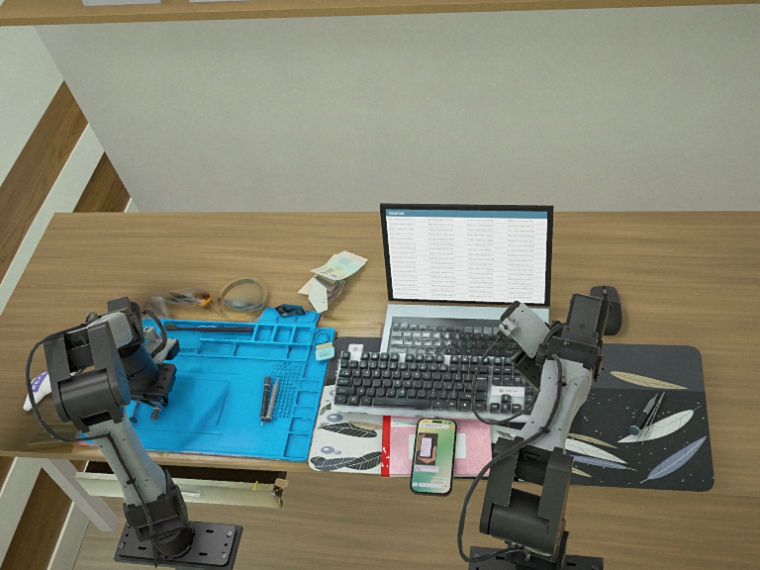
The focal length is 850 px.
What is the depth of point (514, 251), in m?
1.593
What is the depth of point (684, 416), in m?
1.495
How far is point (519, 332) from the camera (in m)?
1.304
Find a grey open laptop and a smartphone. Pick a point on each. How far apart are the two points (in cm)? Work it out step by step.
Grey open laptop: pixel (440, 262), depth ≈ 163.5 cm
Smartphone: pixel (439, 452), depth ≈ 148.7 cm
Difference across the image ≈ 33.8 cm
Depth difference = 163.5 - 148.7 = 14.8 cm
Total distance = √(difference across the image² + depth difference²) = √(33.8² + 14.8²) = 36.9 cm
